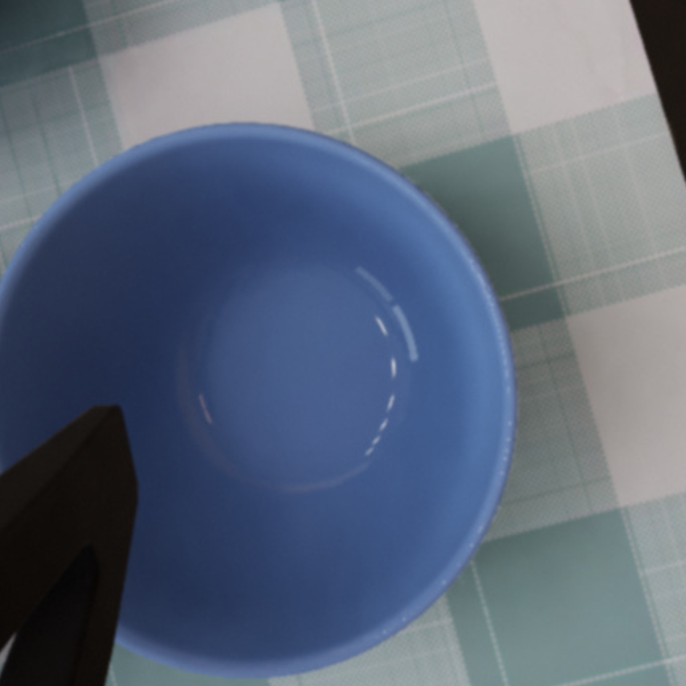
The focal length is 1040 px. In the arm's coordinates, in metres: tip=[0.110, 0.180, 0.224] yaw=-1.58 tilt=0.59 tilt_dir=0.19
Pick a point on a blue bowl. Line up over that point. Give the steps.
Blue bowl: pixel (347, 347)
Where the gripper would land: (519, 304)
Offset right in the image: about -0.065 m
Offset up in the image: about -0.017 m
Image right, in the arm's axes = (cos(yaw), sin(yaw)) = (cos(-1.58), sin(-1.58)) = (-0.009, -1.000)
Image up, in the arm's axes = (-sin(yaw), cos(yaw)) = (1.000, -0.009)
Move = offset right * image right + offset up * image up = -0.065 * (-0.009, -1.000) + (-0.017) * (1.000, -0.009) = (-0.016, 0.065) m
Goal = tip + move = (0.110, 0.180) + (-0.016, 0.065) = (0.094, 0.245) m
Distance to move = sqrt((-0.016)^2 + 0.065^2) = 0.067 m
Lined up before the move (within 0.02 m)? 0.067 >= 0.02, so no
